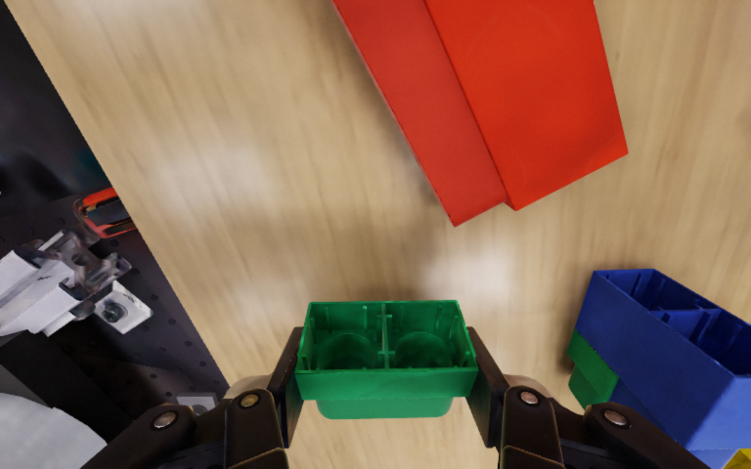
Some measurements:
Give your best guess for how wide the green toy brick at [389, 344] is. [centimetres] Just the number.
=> 6.4
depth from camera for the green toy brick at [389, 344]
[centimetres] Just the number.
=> 12.3
